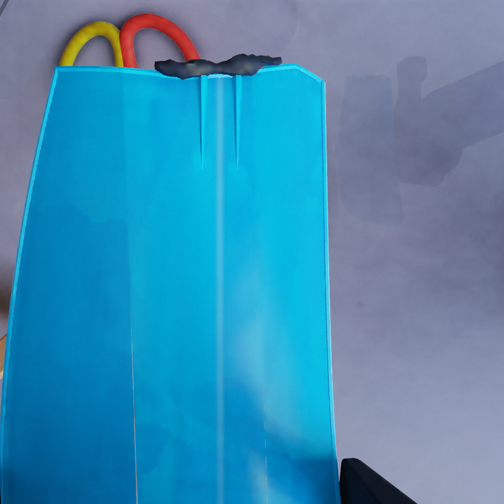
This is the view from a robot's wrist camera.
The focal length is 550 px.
Is the blue plastic fan blade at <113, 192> or the point at <430, 473> nearer my end effector?
A) the point at <430, 473>
B) the blue plastic fan blade
Answer:
B
How far ahead, along the approach direction, is the point at <499, 35> from the gripper fingers?
A) 0.223 metres
B) 0.431 metres
C) 0.835 metres
D) 0.115 metres
Answer:
A
With depth held fixed, what translation aligns the gripper with the point at <499, 35>?
A) 0.168 metres left / 0.083 metres down
B) 0.168 metres right / 0.083 metres up
C) 0.168 metres right / 0.083 metres down
D) 0.168 metres left / 0.083 metres up
Answer:
B
